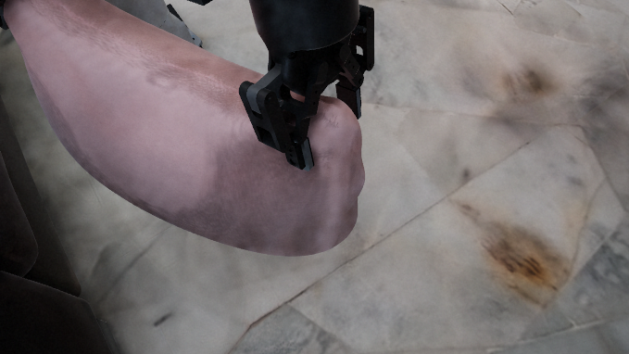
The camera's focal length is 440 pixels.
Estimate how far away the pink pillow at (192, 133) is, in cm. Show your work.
Physical size ≈ 37.9 cm
Opposite edges: (23, 57), (357, 207)
Size in the image = √((357 - 23)² + (207 - 57)²) = 366 px
Depth = focal length × physical size / size in the image = 440 × 37.9 / 366 = 45.6 cm
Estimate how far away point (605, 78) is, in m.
1.046
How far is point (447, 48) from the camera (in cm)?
106.7
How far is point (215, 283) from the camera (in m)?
0.802
